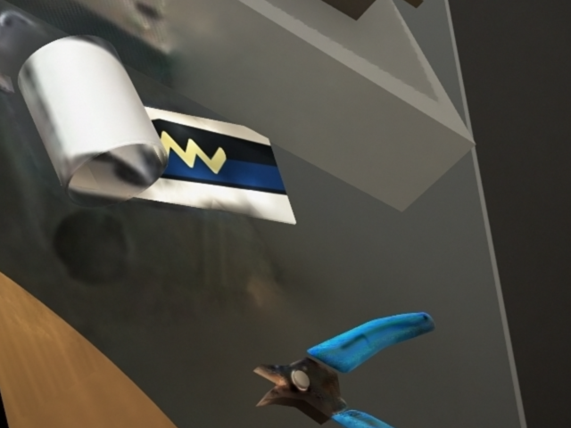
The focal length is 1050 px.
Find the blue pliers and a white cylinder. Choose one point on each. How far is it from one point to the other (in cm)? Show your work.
Blue pliers: at (300, 375), depth ≈ 38.5 cm
White cylinder: at (106, 149), depth ≈ 35.5 cm
Difference across the image ≈ 10.4 cm
Depth difference = 38.5 − 35.5 = 3.0 cm
Straight-line distance = √(difference across the image² + depth difference²) = √(10.4² + 3.0²) = 10.8 cm
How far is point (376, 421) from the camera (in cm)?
39.6
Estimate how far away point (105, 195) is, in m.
0.385
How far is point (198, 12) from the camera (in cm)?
44.0
